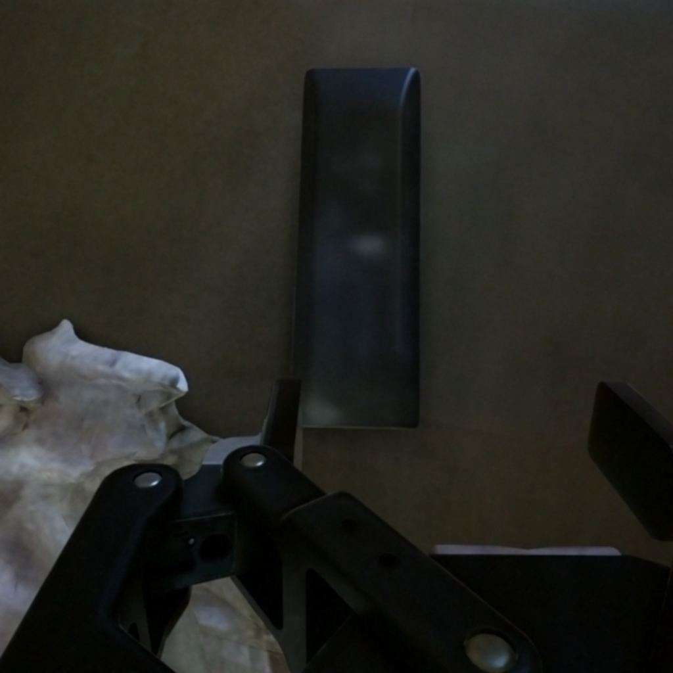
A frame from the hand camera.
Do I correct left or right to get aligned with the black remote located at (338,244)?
left
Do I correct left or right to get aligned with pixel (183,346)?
left
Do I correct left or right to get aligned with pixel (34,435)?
left
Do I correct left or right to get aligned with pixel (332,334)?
left
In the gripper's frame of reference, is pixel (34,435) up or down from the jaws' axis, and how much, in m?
0.057m down
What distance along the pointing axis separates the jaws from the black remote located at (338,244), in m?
0.091m
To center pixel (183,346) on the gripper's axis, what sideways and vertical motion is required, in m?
0.103m left and 0.033m down
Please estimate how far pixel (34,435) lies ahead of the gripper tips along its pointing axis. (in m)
0.079m
